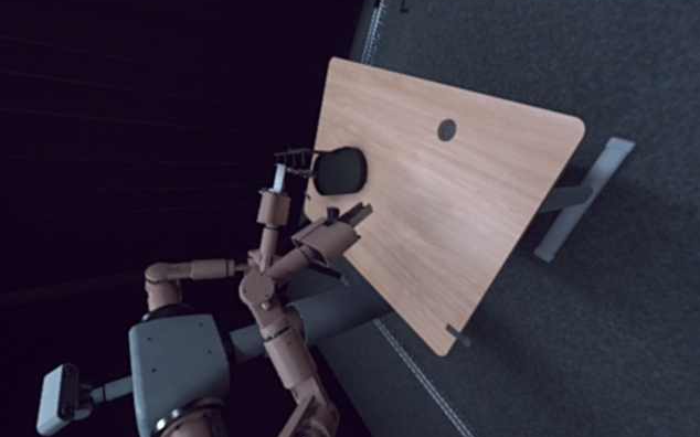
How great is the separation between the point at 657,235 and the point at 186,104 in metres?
2.21

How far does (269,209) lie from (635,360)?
1279mm

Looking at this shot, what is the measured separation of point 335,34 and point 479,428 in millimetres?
2338

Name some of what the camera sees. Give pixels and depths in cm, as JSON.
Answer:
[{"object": "dark key stand", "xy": [333, 178], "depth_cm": 102.5}]

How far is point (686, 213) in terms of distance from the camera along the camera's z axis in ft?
2.59

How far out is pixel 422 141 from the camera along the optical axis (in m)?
0.71

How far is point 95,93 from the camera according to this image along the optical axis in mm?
1480

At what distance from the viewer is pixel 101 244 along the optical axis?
1899 mm

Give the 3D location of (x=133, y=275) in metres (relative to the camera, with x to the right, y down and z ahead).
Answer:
(-1.262, 0.337, 1.643)

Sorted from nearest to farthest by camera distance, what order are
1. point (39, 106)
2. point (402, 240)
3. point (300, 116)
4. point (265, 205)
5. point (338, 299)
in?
point (402, 240) < point (265, 205) < point (338, 299) < point (39, 106) < point (300, 116)

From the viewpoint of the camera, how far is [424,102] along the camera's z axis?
27.21 inches

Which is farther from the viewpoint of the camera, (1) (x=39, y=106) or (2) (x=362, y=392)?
(2) (x=362, y=392)

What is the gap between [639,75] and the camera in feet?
2.78

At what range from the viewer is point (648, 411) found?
2.850ft

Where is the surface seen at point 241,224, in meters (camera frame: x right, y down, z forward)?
(-0.916, 0.059, 2.393)

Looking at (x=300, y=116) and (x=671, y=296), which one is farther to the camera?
(x=300, y=116)

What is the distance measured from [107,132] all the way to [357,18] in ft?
5.23

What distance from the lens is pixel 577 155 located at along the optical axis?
0.98 m
